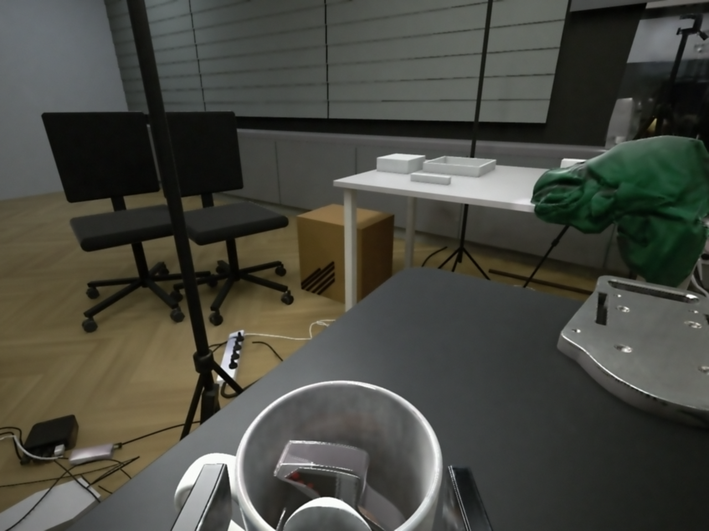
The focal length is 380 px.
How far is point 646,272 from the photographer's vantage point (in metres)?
1.021

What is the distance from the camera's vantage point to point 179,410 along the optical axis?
4.442 feet

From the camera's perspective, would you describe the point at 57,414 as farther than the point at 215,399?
Yes

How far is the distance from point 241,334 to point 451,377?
149.9 cm

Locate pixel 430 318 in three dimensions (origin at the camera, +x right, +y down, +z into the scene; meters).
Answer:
(0.100, 0.070, 0.496)

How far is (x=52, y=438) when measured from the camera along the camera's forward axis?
117.5 cm

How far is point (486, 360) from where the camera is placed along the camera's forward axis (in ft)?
1.363

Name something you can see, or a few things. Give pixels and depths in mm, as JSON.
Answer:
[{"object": "silver metal mounting plate", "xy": [636, 340], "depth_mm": 416}, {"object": "green cloth", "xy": [652, 228], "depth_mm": 970}, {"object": "white tray", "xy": [436, 165], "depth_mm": 1683}]

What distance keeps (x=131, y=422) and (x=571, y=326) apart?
1.418 m

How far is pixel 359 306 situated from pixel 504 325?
192mm

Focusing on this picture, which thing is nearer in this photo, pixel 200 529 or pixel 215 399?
pixel 200 529

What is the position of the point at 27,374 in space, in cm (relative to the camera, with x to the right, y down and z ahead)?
(-133.3, 44.6, 153.4)

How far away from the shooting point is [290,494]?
7.93 inches

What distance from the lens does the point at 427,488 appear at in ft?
0.524

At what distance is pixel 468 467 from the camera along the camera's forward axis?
0.115m

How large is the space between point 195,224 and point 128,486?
170.1cm

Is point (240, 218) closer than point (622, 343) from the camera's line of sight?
No

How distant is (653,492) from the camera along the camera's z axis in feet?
0.898
